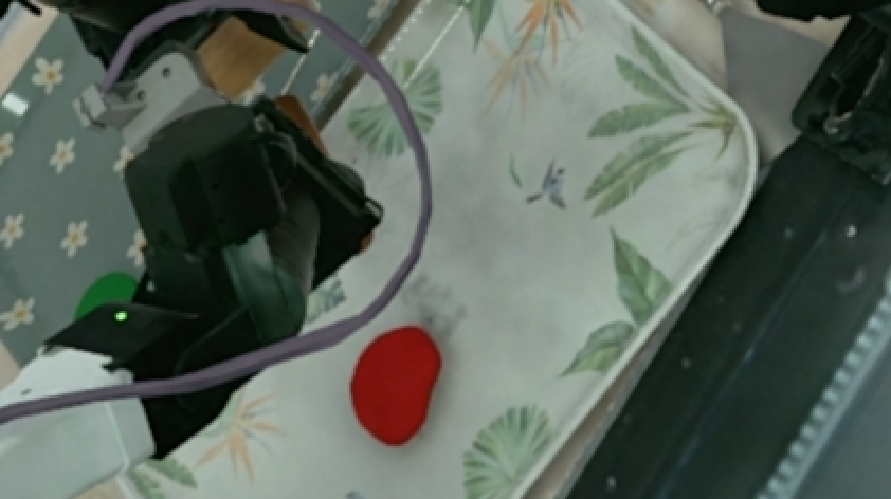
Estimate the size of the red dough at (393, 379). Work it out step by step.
Physical size: about 7.0 cm
Endpoints: (376, 440), (410, 325)
Apparent size = sqrt((410 - 376)^2 + (440 - 325)^2) = 120 px
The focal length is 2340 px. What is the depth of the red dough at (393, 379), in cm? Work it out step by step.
Depth = focal length * physical size / apparent size = 2340 * 7.0 / 120 = 136.5 cm
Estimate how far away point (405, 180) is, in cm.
149.5
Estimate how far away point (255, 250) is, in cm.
119.5
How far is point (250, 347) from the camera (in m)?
1.177
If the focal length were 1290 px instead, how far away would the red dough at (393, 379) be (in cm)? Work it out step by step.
Depth = focal length * physical size / apparent size = 1290 * 7.0 / 120 = 75.2 cm
